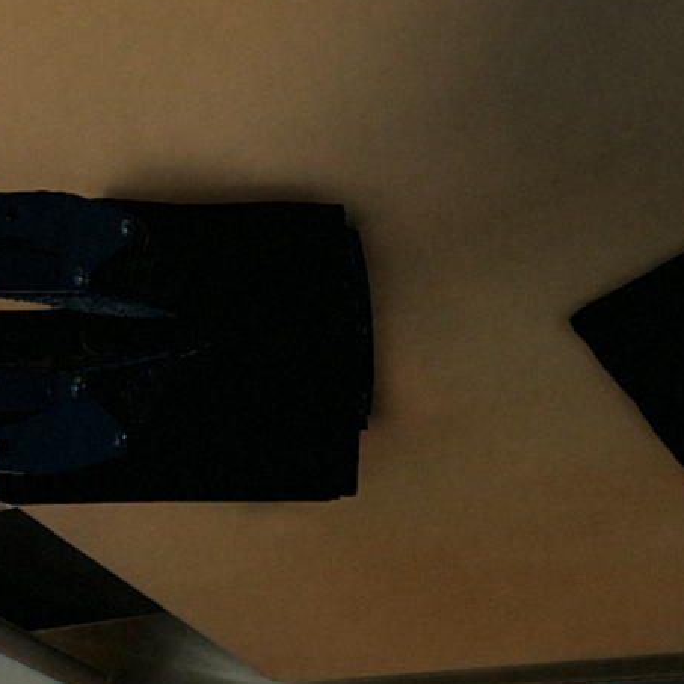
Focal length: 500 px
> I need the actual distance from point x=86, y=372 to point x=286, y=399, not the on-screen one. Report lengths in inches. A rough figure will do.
3 in
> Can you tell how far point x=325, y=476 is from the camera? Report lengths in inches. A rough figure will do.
9 in
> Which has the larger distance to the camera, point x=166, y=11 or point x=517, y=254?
point x=517, y=254
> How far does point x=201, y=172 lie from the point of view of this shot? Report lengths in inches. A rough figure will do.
10 in
